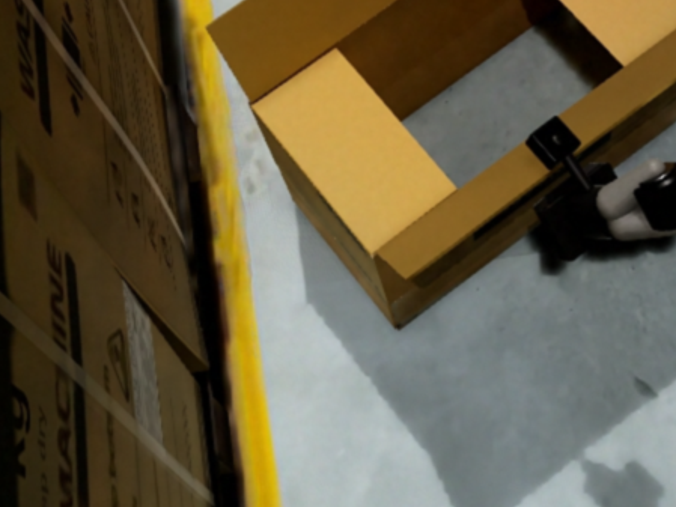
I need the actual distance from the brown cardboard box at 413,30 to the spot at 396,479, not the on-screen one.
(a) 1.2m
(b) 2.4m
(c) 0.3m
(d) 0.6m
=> d
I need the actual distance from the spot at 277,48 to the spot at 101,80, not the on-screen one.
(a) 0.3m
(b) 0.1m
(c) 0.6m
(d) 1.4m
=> a
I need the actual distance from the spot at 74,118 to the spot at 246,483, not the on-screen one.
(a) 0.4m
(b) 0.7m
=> b
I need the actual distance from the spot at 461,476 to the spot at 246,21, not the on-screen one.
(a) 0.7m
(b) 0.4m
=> a
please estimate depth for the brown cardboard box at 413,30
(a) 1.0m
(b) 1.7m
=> b
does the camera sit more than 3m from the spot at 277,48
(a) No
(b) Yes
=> a
